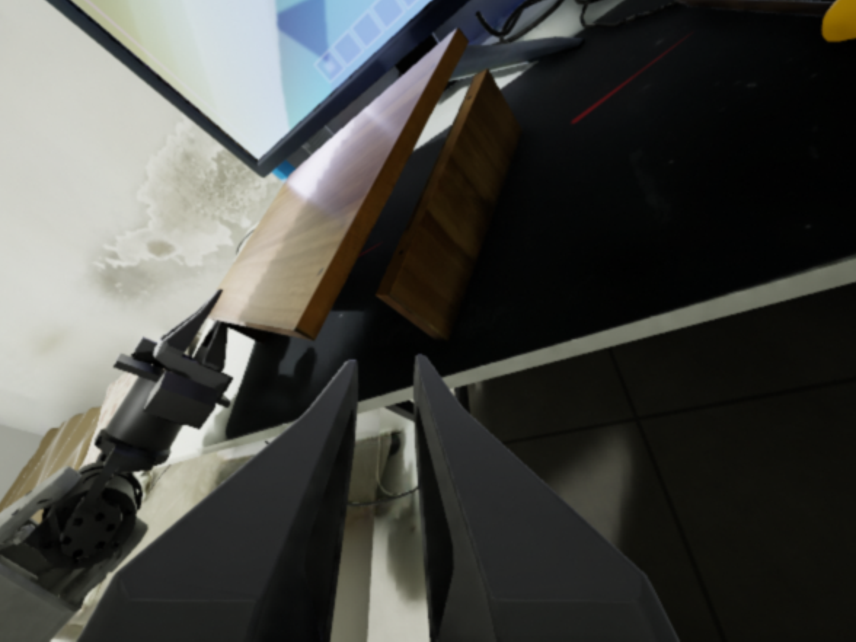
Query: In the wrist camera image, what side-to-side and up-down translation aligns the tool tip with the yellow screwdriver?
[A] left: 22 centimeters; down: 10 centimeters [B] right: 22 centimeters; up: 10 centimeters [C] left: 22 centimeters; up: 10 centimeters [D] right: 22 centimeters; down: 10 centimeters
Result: [B]
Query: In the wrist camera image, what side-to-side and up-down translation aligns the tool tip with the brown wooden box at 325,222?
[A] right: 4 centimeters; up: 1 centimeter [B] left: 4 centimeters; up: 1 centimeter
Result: [B]
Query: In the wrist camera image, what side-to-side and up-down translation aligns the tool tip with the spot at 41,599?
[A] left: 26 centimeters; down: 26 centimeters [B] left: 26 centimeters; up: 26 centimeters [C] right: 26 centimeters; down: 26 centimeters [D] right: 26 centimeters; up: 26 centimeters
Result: [A]
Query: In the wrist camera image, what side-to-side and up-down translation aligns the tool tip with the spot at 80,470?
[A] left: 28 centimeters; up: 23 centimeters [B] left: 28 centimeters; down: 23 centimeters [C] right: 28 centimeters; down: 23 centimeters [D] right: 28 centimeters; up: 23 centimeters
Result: [B]
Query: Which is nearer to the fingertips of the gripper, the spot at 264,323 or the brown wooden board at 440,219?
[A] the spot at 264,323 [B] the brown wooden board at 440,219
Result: [A]
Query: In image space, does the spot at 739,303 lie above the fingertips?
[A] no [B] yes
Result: [B]
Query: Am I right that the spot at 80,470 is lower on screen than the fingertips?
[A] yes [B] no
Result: [A]
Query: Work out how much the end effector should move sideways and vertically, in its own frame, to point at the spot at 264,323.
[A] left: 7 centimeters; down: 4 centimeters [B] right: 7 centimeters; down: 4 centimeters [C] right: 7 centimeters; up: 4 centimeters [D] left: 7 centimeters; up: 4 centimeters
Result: [A]
